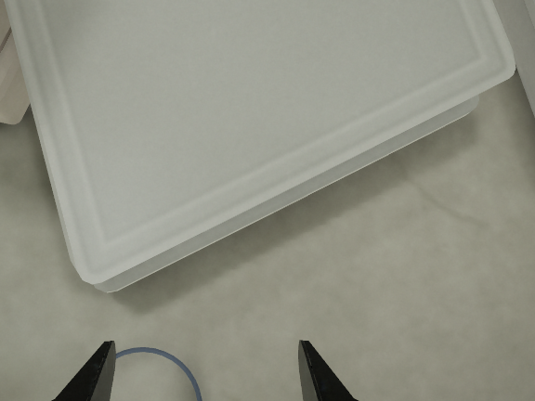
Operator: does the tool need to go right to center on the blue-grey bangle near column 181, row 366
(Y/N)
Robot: N
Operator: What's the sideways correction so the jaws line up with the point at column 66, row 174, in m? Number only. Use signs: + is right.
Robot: -0.048
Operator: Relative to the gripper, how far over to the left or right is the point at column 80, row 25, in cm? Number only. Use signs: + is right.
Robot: -4.6
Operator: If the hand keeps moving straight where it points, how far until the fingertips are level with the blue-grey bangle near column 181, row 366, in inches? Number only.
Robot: 3.5
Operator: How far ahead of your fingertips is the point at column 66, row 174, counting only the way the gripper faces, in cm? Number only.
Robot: 7.4
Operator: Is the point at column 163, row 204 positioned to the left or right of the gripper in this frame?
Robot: left
